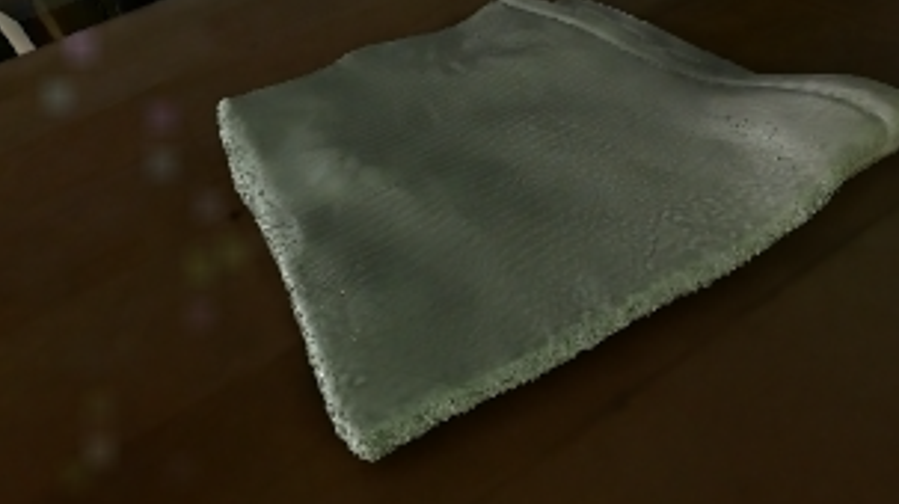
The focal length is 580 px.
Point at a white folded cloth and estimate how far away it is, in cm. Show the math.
Pixel: (559, 155)
Edges: (285, 285), (794, 74)
Apparent size = sqrt((794 - 285)**2 + (285 - 74)**2) = 551 px
Actual size ~ 20.3 cm
Distance = focal length * actual size / apparent size = 580 * 20.3 / 551 = 21.4 cm
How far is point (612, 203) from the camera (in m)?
0.200
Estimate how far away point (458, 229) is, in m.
0.201
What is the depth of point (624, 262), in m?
0.181
